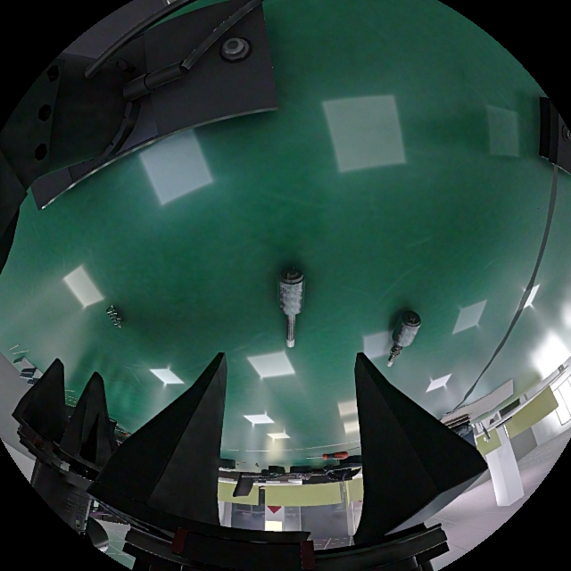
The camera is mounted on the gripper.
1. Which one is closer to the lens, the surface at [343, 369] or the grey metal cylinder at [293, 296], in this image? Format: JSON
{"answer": "grey metal cylinder at [293, 296]"}
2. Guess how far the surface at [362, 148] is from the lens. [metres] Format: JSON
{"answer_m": 0.118}
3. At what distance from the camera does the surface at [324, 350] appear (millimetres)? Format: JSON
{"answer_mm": 237}
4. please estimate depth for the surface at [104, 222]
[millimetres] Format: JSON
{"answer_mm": 141}
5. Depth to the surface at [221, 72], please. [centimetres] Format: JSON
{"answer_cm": 6.9}
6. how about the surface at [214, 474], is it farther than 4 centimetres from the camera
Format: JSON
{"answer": true}
